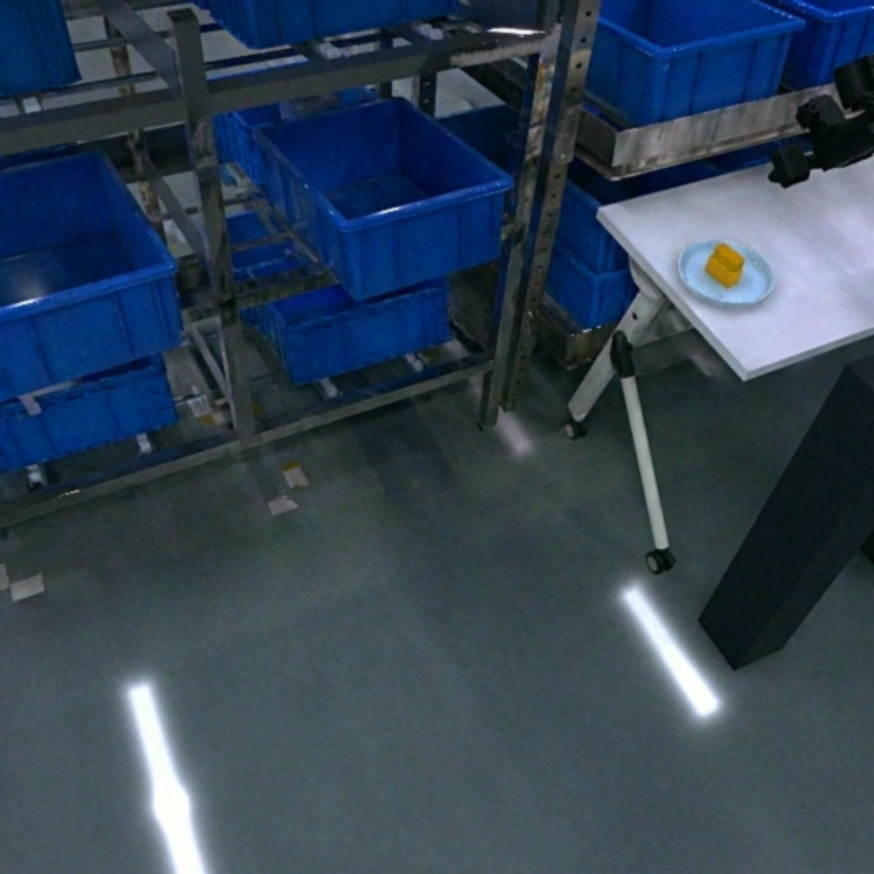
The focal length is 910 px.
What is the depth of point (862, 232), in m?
1.877
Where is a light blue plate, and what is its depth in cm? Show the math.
Location: (698, 256)
Edge pixels: (680, 273), (774, 273)
Size in pixels = 774 - 680 = 94 px
Physical size: about 18.1 cm
Depth = focal length * physical size / size in pixels = 910 * 18.1 / 94 = 175.2 cm
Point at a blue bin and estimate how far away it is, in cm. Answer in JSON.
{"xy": [388, 204], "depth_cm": 197.9}
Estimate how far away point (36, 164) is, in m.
1.740
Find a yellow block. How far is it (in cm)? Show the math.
Location: (719, 262)
Edge pixels: (712, 255), (739, 276)
Size in pixels = sqrt((739 - 712)^2 + (276 - 255)^2) = 34 px
Physical size: about 6.6 cm
Depth = focal length * physical size / size in pixels = 910 * 6.6 / 34 = 176.6 cm
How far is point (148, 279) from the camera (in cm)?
146.9
